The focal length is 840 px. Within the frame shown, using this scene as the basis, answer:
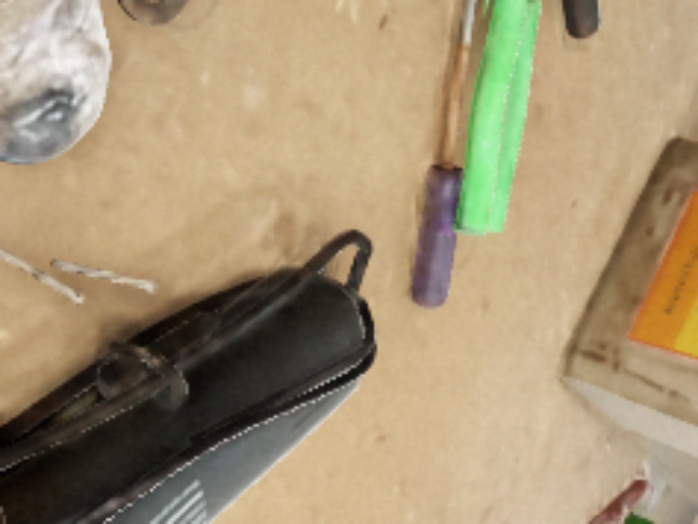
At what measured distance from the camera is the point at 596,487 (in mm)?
931

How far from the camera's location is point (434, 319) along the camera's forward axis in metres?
0.58

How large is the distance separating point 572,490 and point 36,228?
2.299 ft

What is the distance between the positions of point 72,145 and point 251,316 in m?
0.11

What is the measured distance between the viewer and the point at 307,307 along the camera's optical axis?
0.40m

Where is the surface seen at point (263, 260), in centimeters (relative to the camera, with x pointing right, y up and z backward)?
(-4.6, 0.0, -44.1)

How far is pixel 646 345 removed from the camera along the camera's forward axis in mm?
719

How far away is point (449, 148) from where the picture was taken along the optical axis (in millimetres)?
517

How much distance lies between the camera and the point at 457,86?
0.51 meters

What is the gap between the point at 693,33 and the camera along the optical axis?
75.8 centimetres

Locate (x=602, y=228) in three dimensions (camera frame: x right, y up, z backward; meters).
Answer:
(0.210, 0.025, -0.740)

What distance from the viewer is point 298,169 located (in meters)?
0.44
